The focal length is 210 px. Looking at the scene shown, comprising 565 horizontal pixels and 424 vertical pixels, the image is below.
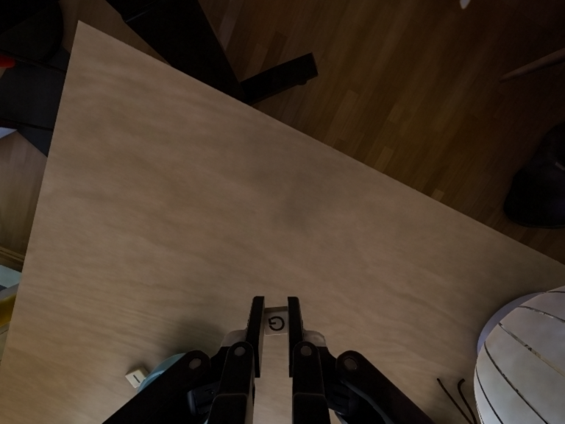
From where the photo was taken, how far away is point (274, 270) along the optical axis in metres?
0.197

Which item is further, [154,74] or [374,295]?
[374,295]

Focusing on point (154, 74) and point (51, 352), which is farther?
point (51, 352)

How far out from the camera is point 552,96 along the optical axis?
87.9 cm

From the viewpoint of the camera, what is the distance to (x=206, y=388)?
0.086 m

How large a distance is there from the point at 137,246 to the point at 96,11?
116.2cm

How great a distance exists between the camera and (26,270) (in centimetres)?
19.5

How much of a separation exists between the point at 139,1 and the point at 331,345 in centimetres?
46.3

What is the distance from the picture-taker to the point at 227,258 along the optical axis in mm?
194

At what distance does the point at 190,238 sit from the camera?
190 millimetres

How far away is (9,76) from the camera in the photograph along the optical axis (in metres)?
0.838

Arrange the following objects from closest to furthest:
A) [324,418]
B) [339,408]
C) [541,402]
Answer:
[324,418] < [339,408] < [541,402]

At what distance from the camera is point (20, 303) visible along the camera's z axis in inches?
7.97

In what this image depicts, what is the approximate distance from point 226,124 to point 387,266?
19.2cm

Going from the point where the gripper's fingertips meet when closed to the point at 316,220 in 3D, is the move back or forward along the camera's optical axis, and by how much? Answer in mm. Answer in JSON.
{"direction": "forward", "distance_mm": 47}

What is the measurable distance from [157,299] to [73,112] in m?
0.174

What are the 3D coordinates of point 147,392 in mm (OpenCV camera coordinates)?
(-50, 67, 77)

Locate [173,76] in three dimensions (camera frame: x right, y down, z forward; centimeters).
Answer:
(-8.4, -10.5, 16.1)

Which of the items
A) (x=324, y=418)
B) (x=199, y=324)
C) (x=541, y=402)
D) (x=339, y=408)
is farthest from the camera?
(x=199, y=324)

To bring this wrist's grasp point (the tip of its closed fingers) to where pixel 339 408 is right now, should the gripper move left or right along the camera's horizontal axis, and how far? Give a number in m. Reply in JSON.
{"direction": "right", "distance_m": 0.028}

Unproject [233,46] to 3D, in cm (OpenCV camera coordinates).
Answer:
(-19.4, -65.6, 82.9)

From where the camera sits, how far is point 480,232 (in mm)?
191

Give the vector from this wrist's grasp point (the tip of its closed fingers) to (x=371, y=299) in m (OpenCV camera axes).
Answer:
(0.091, 0.021, 0.064)

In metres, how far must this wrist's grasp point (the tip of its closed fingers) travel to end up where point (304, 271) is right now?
0.063

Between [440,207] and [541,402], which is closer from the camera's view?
[541,402]

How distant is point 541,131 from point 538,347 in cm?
130.4

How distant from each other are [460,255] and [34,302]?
41.0 centimetres
